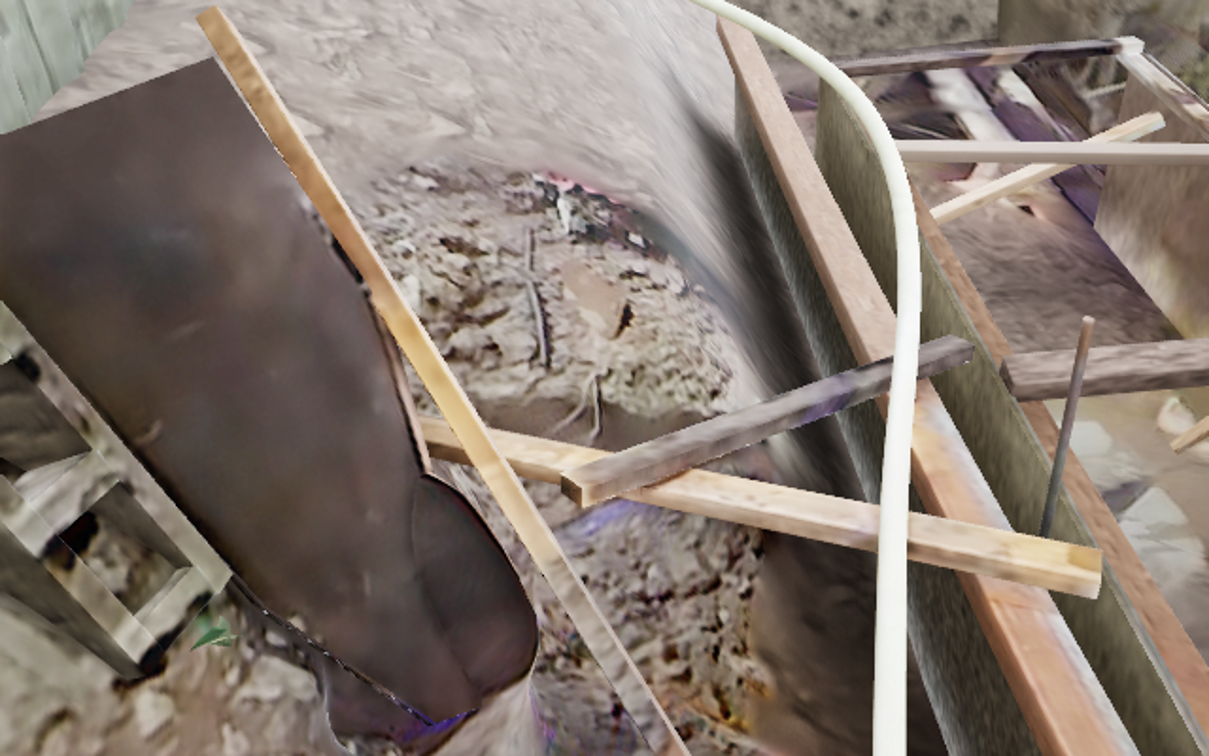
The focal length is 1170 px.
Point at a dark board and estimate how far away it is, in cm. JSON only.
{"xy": [261, 431], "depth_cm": 91.1}
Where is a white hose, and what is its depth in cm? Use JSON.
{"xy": [898, 496], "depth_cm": 93.0}
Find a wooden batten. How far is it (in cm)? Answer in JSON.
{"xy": [703, 439], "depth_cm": 101.7}
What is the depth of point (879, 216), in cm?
191.6
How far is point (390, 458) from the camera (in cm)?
98.8
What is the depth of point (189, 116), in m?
0.906
